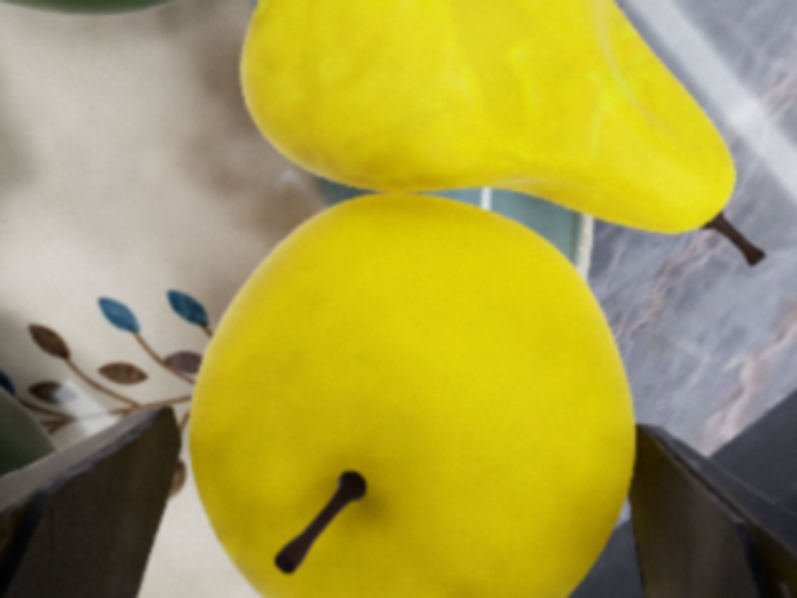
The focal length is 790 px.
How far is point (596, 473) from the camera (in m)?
0.11
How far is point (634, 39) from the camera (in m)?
0.14
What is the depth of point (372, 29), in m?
0.11
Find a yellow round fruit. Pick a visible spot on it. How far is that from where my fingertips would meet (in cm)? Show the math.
Where the fingertips would meet: at (399, 411), depth: about 14.3 cm
Yellow round fruit: at (341, 432), depth: about 11.3 cm
Ahead = object depth - fingertip depth = 11.3 - 14.3 = -3.0 cm
Right of the fingertips: about -0.7 cm
Down from the fingertips: about -0.2 cm
Distance = sqrt(ahead^2 + right^2 + down^2) = sqrt((-3.0)^2 + (-0.7)^2 + (-0.2)^2) = 3.1 cm
